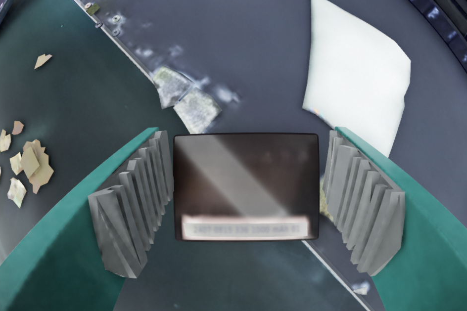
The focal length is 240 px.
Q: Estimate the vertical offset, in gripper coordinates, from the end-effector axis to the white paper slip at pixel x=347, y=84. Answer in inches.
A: The gripper should go 0.9 in up.
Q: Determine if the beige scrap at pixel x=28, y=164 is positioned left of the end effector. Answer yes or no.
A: Yes.
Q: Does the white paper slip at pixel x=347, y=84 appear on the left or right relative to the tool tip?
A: Right, no doubt.
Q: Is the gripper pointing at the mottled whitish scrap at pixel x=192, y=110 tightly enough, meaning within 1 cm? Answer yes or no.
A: No.
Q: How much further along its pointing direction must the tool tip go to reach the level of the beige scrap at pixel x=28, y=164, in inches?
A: Estimated 1.9 in.
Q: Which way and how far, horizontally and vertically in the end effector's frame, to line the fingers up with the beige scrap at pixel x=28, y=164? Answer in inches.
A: You'd move 6.6 in left and 0.8 in down.
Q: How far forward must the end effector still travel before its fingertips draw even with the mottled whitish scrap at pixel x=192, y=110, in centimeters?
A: About 4.6 cm, forward only.
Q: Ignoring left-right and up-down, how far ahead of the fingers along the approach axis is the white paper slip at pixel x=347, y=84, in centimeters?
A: The white paper slip at pixel x=347, y=84: 6.0 cm.
